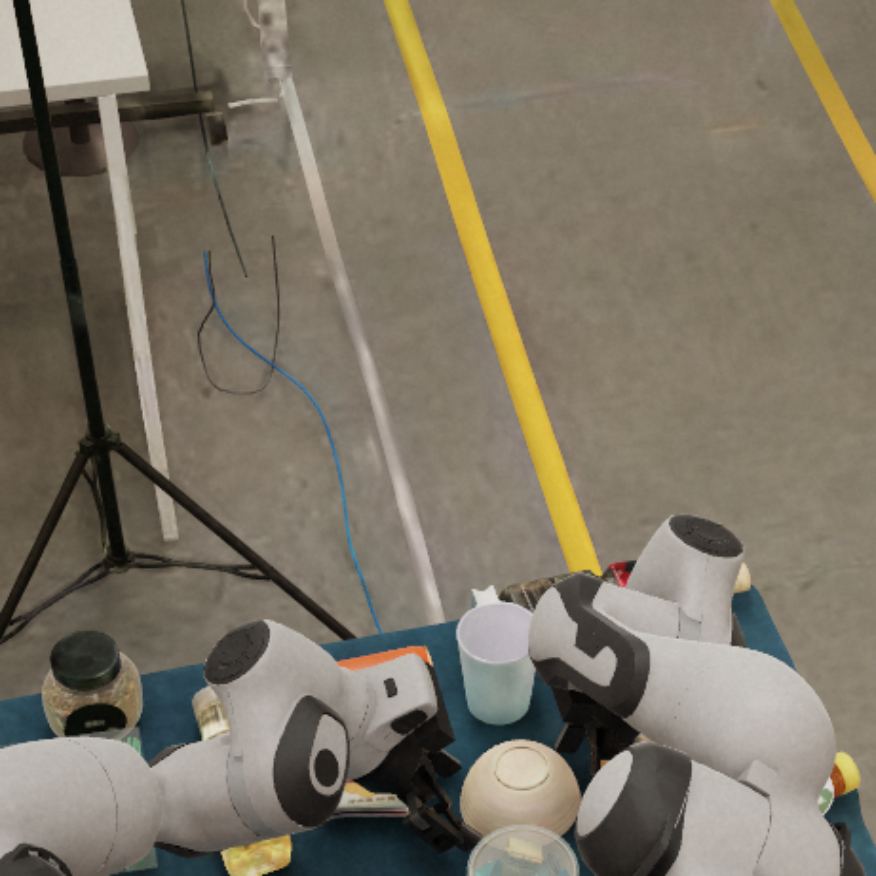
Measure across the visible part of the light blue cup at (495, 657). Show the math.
Real span ≈ 13.7 cm
Opposite edges: (491, 585), (500, 723)
Apparent span = √((500 - 491)² + (723 - 585)²) = 138 px
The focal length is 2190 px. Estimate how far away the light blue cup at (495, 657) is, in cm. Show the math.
Depth = focal length · real span / apparent span = 2190 · 13.7 / 138 = 217.4 cm
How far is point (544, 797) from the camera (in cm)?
206.3
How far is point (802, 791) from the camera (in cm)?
154.3
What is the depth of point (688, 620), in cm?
186.0
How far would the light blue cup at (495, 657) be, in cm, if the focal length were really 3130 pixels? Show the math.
Depth = focal length · real span / apparent span = 3130 · 13.7 / 138 = 310.7 cm
